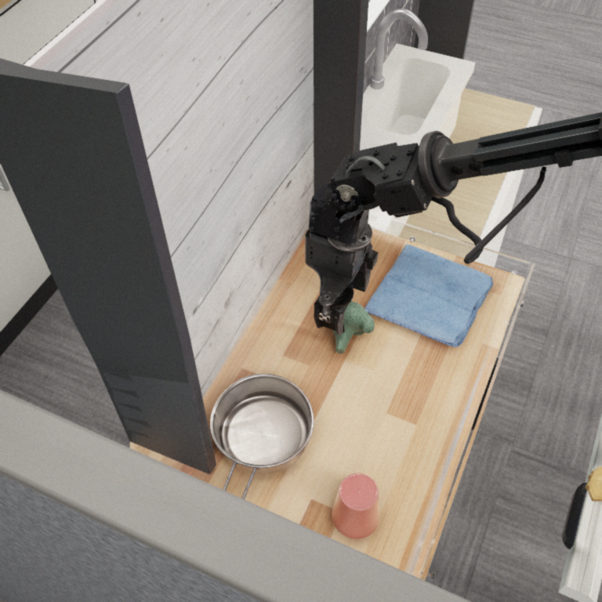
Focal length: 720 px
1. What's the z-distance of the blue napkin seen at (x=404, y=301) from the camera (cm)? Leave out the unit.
76.6
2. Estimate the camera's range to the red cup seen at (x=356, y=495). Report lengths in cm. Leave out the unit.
58.8
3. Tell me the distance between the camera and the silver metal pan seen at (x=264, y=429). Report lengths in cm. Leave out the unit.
68.3
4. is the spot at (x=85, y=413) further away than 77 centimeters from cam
Yes
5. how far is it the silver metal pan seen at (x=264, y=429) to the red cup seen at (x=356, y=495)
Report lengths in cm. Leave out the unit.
13.0
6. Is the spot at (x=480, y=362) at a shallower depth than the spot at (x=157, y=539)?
No
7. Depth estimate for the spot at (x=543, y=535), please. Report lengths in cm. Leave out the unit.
122.0
